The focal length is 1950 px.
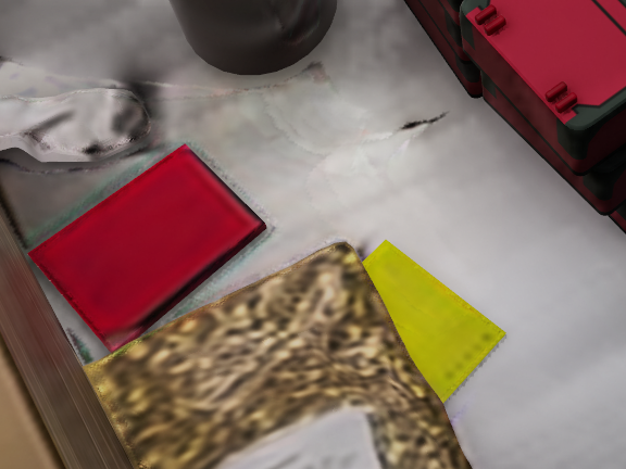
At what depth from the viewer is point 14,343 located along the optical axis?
33.89 inches

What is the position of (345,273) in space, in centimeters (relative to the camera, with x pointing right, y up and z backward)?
(1.8, -2.1, -108.1)

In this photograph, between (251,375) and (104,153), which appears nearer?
(251,375)

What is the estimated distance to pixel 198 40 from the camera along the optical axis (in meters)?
1.129

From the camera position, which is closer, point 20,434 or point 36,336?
point 20,434

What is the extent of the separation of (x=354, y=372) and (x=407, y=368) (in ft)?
0.098

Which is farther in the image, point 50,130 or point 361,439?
point 50,130

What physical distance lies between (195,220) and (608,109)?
0.875 feet

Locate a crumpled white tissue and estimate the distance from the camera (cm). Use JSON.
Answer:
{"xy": [57, 119], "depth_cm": 113.4}

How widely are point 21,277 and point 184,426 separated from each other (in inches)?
4.65

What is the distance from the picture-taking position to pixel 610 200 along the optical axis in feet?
3.330

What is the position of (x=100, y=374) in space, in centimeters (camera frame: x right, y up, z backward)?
(-11.7, -7.7, -107.7)

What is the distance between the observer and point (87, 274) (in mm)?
1106

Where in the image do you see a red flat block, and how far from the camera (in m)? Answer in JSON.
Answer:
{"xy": [183, 200], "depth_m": 1.116}

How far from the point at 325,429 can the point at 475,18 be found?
224 mm

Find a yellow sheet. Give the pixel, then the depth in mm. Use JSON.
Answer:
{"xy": [451, 353], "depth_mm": 1055}

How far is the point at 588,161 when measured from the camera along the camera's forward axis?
98.2 centimetres

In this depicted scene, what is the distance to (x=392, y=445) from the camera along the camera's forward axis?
101.0cm

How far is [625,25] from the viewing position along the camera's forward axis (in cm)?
97.4

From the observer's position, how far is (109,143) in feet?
3.733
